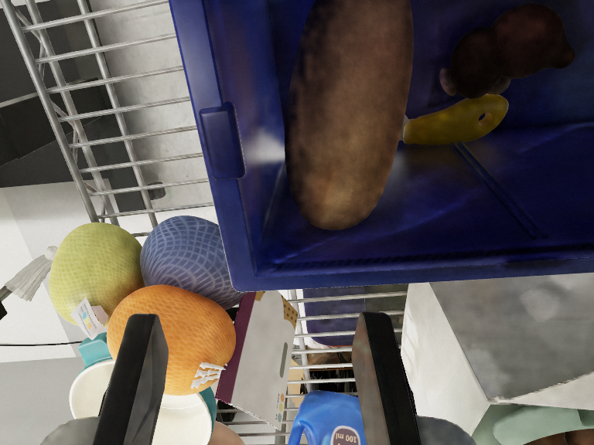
Question: How far away from the viewer does the yellow toy at (466, 123) sit? [mm] Tell me briefly.
Answer: It's about 249 millimetres away.

Question: What's the distance from my viewpoint to pixel (508, 90)? [mm] Tell me briefly.
Answer: Depth: 254 millimetres.

Question: Work out how far the brown plush toy at (493, 68) is from the yellow toy at (466, 123). [mm] Tell me briefly.
Answer: 37 millimetres

Question: what depth is pixel (462, 348) at
[mm] Tell me briefly.
Answer: 228 millimetres or so.

